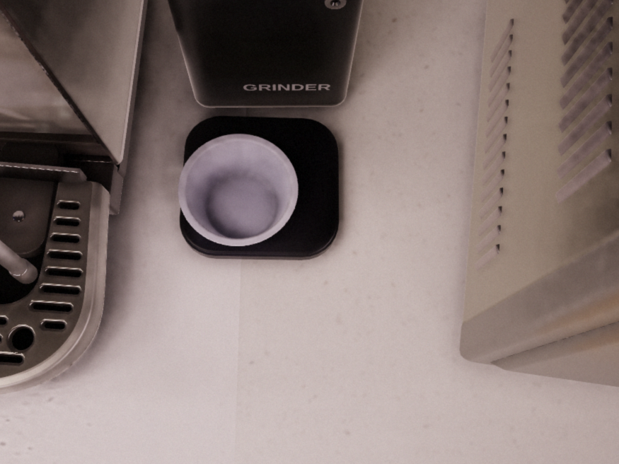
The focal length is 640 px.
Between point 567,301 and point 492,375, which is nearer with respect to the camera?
point 567,301

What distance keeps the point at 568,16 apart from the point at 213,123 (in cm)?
25.6

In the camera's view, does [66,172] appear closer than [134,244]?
Yes

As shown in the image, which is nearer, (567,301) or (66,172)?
(567,301)

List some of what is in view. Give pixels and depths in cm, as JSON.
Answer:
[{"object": "drip tray grid", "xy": [13, 311], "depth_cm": 39.6}, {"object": "small plastic container", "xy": [230, 177], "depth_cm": 45.7}]

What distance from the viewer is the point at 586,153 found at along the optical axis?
26.1cm

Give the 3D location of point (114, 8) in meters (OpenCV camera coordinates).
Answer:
(-0.126, -0.145, 0.422)

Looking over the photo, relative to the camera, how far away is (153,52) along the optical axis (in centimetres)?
50.4

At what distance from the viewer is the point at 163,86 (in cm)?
49.5

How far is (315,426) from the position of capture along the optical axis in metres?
0.426

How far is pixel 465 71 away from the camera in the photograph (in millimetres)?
509

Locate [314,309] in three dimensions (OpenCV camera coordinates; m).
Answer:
(0.004, 0.054, 0.449)

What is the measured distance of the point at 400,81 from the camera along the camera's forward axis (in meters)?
0.504

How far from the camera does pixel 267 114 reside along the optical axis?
1.613ft

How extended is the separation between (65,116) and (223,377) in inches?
7.68

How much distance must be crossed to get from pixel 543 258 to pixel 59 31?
26.6cm

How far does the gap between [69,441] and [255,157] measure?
222mm

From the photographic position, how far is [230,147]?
43.3 cm
